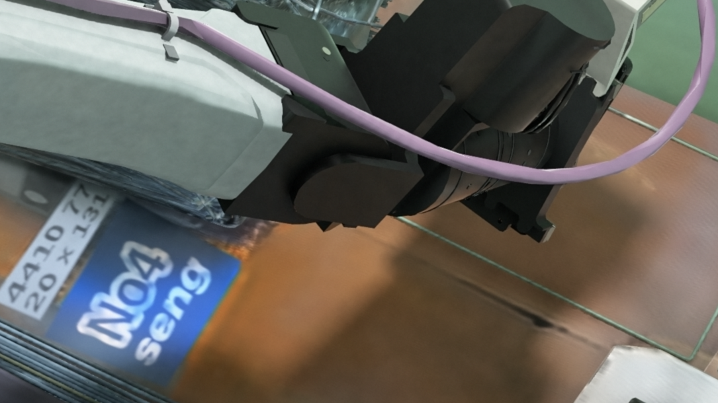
- Relative to the camera, is pixel (421, 261) farther off than pixel (10, 67)?
- yes
- How far apart, point to point, are pixel (257, 254) and pixel (251, 308)? A rough figure will do.
- 3 centimeters
- How far away does pixel (251, 308) sit from the point where this was shot? A rough figure will do.
- 101 centimeters
- How much farther than pixel (116, 48) is pixel (257, 254) from the camera? A rough figure will do.
- 33 centimeters
- Work out how far pixel (535, 43) is from pixel (421, 261). A rough figure will do.
- 26 centimeters
